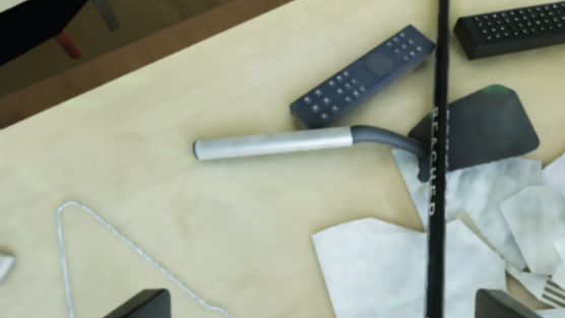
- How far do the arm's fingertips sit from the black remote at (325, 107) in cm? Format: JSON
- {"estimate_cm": 29.8}
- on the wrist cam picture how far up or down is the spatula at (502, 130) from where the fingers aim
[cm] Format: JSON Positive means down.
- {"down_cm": -8.3}
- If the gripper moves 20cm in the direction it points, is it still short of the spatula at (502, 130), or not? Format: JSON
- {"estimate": true}
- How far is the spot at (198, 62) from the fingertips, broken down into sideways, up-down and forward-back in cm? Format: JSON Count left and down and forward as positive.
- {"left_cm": 14.9, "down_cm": -17.0, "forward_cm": 32.2}
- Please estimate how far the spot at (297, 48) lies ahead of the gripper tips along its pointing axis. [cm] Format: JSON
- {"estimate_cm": 34.1}
